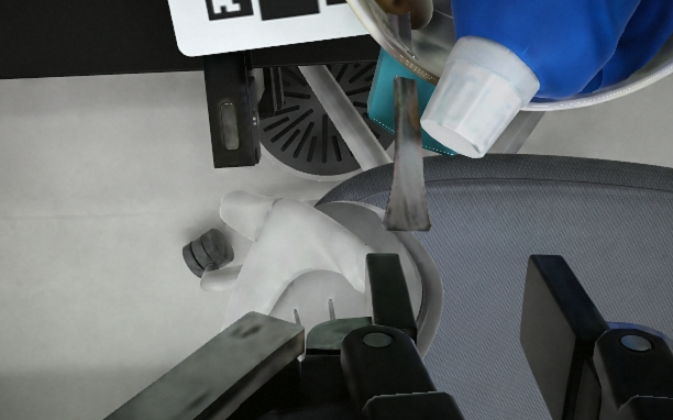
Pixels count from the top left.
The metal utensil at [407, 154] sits 22 centimetres from the camera.
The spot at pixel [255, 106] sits 31 centimetres from the camera.
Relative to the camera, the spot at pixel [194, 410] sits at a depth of 10 centimetres.
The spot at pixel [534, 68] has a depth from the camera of 20 centimetres.
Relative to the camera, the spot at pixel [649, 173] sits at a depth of 61 centimetres.
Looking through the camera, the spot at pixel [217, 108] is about 29 centimetres away.
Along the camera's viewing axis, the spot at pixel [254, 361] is 11 centimetres out.
